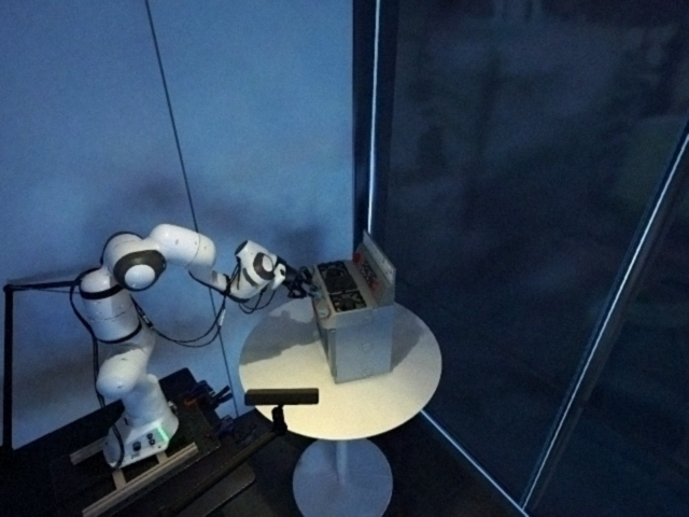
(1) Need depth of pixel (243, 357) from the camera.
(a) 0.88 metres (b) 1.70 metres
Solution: b
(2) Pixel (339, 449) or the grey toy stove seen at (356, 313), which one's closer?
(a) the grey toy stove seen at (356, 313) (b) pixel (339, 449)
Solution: a
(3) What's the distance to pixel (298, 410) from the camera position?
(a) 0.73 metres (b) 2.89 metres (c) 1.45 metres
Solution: c
